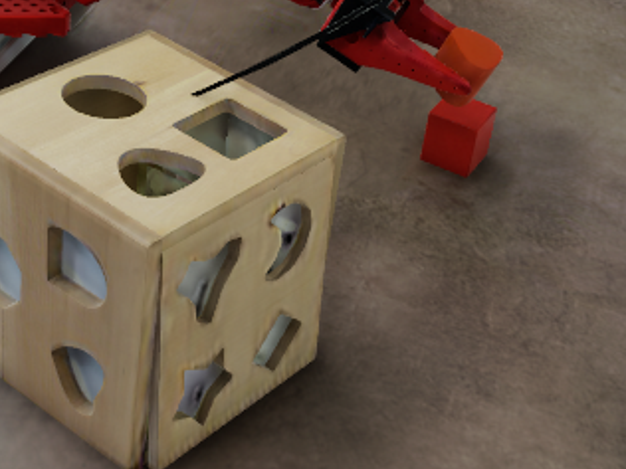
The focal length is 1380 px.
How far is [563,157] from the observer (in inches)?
37.88

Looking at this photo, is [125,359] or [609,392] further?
[609,392]

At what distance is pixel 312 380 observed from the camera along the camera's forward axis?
2.443 ft

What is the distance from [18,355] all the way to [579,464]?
291mm

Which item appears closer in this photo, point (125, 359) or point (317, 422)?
point (125, 359)

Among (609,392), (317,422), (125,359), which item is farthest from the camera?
(609,392)

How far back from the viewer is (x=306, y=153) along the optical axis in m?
0.665

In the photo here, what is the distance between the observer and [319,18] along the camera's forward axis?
1083 mm

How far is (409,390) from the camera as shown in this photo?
2.454 ft

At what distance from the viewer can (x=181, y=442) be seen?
681mm

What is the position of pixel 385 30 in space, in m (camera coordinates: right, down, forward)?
(0.044, -0.124, 0.833)

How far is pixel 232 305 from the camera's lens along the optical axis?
2.188ft

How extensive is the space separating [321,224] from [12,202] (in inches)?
6.11

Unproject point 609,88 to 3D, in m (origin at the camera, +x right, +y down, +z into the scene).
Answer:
(0.229, -0.113, 1.053)

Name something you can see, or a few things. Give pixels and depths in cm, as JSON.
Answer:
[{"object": "wooden box", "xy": [46, 202], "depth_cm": 62.7}, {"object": "orange rounded triangle block", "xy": [474, 60], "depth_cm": 85.2}, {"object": "red cube", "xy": [454, 127], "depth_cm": 90.8}]

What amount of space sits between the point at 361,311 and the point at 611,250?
0.608 feet

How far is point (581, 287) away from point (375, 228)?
13.2cm

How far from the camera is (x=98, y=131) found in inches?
25.88
